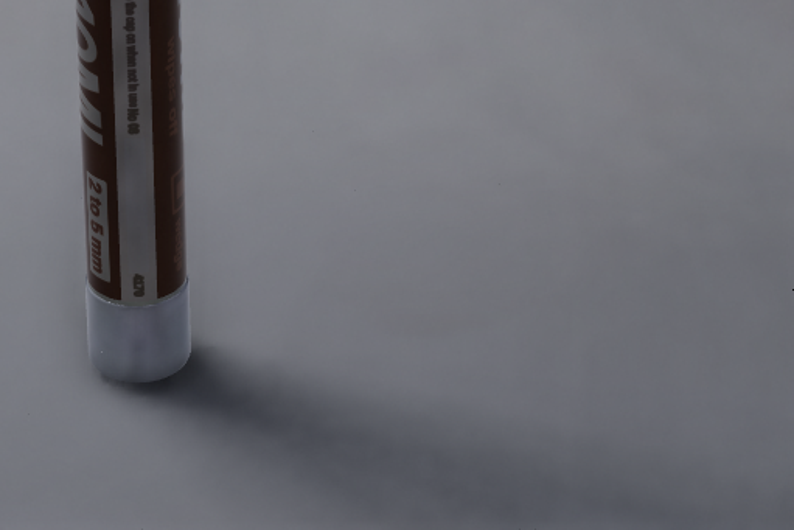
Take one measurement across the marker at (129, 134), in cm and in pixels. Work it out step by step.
Real span ≈ 1.7 cm
Edges: (80, 136), (184, 132)
Span in the image = √((184 − 80)² + (136 − 132)²) = 104 px
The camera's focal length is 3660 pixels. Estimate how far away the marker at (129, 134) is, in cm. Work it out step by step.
Distance from the camera = focal length × real span / span in the image = 3660 × 1.7 / 104 = 59.8 cm
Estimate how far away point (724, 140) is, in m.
0.692
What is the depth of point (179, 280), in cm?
62.2
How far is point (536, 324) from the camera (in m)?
0.644
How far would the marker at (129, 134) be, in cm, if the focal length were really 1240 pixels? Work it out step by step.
Distance from the camera = focal length × real span / span in the image = 1240 × 1.7 / 104 = 20.3 cm
